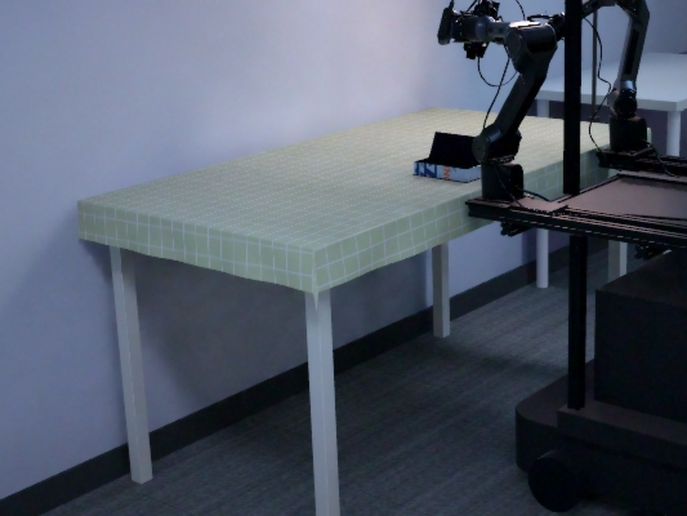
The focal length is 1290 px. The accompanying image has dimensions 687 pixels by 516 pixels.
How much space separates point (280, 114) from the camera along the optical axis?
11.927 feet

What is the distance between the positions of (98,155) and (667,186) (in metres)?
1.399

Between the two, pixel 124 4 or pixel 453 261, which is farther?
pixel 453 261

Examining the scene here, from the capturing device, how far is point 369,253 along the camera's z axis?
9.146 ft

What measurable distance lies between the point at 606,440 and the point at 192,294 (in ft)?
3.850

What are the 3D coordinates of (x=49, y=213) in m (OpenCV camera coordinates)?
(-0.699, -0.106, 3.080)

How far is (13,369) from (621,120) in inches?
65.54

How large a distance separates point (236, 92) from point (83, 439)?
39.40 inches

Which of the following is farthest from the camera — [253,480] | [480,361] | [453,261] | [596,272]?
[596,272]

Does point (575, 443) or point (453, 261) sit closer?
point (575, 443)

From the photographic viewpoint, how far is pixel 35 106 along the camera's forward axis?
3.001 m

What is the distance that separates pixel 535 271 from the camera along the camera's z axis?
15.762 feet

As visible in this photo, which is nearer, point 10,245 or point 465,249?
point 10,245

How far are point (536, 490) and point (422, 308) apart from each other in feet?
4.168

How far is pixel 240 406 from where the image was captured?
3682 millimetres

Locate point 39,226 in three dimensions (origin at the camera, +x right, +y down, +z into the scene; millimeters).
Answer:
(-719, -75, 3063)

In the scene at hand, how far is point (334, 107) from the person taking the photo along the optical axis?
3.808 m

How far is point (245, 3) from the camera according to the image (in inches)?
136.37

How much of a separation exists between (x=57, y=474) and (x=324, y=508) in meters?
0.746

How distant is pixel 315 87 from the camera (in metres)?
3.729

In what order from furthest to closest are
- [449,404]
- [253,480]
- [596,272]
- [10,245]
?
1. [596,272]
2. [449,404]
3. [253,480]
4. [10,245]

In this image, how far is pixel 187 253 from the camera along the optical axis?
9.534 ft

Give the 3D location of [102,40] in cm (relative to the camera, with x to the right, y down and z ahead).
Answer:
(-58.0, -52.3, 311.9)
